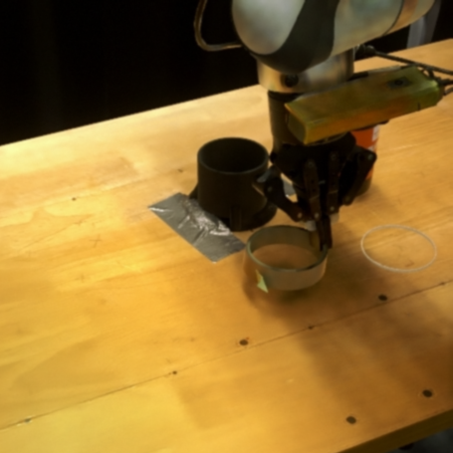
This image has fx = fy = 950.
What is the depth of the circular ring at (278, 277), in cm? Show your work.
Physical size ≈ 8.3 cm
Edges: (243, 258), (326, 258)
Size in pixels = 326 - 243 = 83 px
Distance from the camera = focal length · physical size / size in pixels = 950 · 8.3 / 83 = 95.0 cm
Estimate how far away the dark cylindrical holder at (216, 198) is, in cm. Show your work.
Physical size ≈ 13.8 cm
Edges: (184, 239), (266, 150)
Size in pixels = √((266 - 184)² + (239 - 150)²) = 121 px
Distance from the camera = focal length · physical size / size in pixels = 950 · 13.8 / 121 = 108.3 cm
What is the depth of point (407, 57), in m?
1.380
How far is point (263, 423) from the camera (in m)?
0.840
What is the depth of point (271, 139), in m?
1.210
